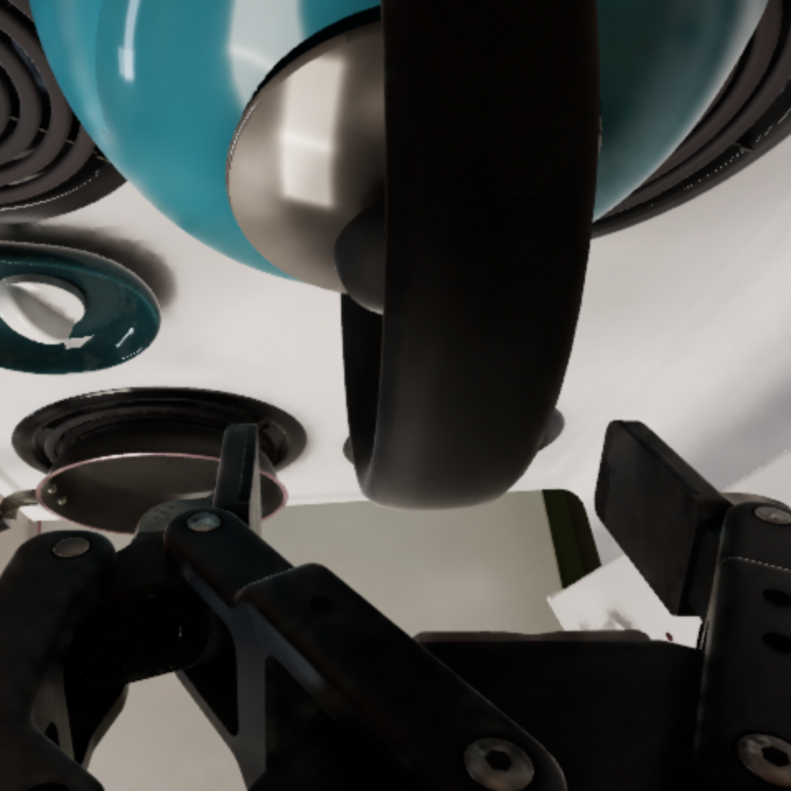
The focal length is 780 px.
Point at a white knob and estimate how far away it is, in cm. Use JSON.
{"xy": [33, 310], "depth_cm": 42.2}
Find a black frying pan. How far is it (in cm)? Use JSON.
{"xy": [147, 454], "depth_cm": 56.3}
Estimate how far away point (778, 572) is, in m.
0.096
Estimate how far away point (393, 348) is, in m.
0.131
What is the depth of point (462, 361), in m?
0.129
